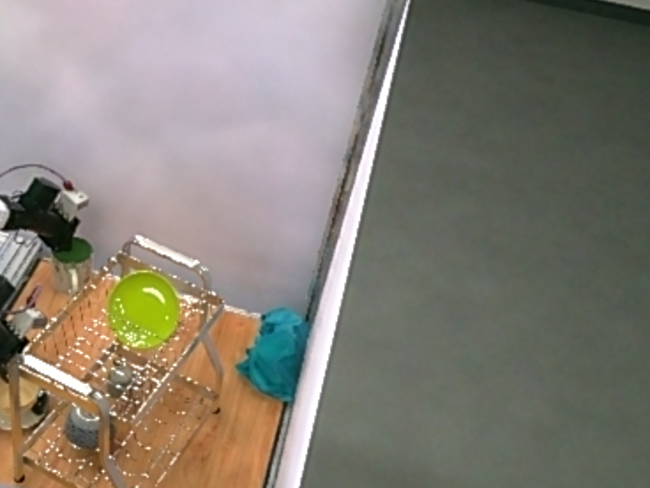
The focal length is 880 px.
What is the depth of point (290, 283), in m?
2.237
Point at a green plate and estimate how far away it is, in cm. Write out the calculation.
Position in the image: (138, 305)
Endpoints: (108, 309), (179, 309)
Span in the image = 179 - 108 = 71 px
Actual span ~ 14.7 cm
Distance from the camera = focal length * actual span / span in the image = 880 * 14.7 / 71 = 182.2 cm
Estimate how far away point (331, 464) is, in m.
2.859
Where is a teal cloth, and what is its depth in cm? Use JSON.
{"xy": [279, 333], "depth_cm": 208.7}
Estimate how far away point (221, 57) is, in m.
1.855
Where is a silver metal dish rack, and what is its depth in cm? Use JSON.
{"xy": [76, 388], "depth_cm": 149.5}
